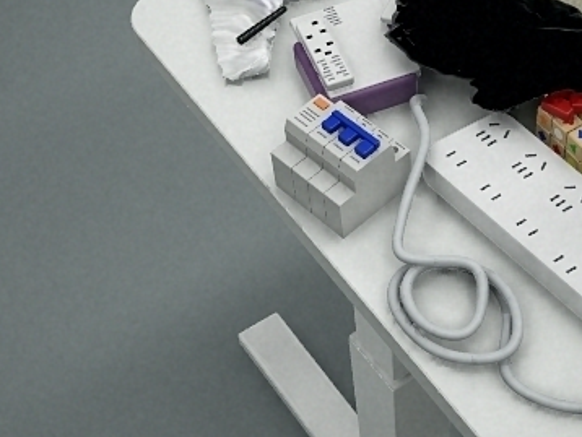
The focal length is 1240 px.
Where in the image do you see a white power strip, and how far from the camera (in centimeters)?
(490, 189), 93.6 centimeters

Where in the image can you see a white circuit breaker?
(319, 147)

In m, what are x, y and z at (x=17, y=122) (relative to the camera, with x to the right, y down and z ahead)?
(-0.453, -0.158, 2.083)

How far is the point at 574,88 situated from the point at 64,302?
108.6 cm

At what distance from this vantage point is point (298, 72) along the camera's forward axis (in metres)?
1.076

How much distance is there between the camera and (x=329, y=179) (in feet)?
3.094

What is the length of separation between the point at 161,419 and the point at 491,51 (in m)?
0.909

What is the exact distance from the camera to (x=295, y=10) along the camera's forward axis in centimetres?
112.4

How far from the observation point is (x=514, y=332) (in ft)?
2.859

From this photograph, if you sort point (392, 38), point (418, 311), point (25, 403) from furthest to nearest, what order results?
point (25, 403) → point (392, 38) → point (418, 311)

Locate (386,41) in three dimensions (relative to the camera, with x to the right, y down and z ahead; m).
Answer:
(0.079, -0.147, 1.044)

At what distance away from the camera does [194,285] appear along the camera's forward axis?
1.840m

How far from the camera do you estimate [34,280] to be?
1875 mm

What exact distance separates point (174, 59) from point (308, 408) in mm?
691

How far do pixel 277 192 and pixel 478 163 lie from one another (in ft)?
0.532

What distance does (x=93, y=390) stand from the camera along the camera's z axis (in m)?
1.744

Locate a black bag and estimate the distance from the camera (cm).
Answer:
[540, 36], 93.6 cm

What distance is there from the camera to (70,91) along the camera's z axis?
2.115 meters

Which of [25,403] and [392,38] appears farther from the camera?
[25,403]
